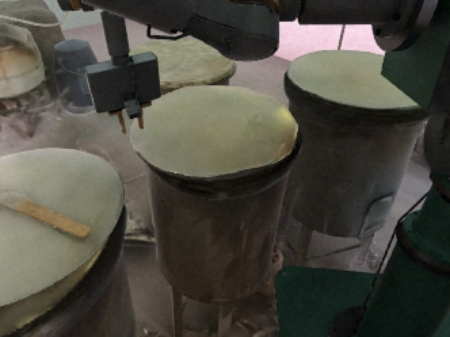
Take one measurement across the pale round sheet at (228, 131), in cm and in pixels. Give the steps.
Real span ≈ 38.9 cm
Endpoints: (130, 131), (297, 131)
Span in pixels = 297 - 130 = 167 px
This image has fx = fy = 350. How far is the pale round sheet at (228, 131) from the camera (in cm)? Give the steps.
Distance = focal length · real span / span in pixels = 350 · 38.9 / 167 = 81.5 cm
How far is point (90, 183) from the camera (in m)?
0.672
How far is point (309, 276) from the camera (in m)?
1.106
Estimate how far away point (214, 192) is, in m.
0.696
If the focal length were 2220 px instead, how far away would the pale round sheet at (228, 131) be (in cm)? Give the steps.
Distance = focal length · real span / span in pixels = 2220 · 38.9 / 167 = 517.1 cm
